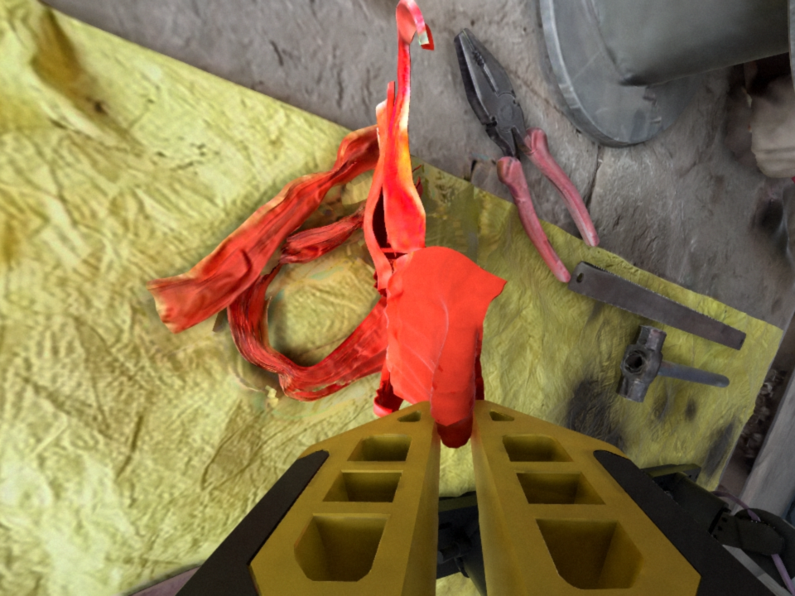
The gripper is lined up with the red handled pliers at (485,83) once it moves 2 cm to the right and 11 cm up.
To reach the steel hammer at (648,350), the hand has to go right.
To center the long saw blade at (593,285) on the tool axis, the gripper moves 14 cm to the right and 5 cm down.
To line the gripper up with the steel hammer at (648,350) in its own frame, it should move 23 cm to the right and 14 cm down.
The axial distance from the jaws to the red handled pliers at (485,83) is 18 cm.
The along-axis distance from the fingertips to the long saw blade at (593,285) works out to 23 cm.
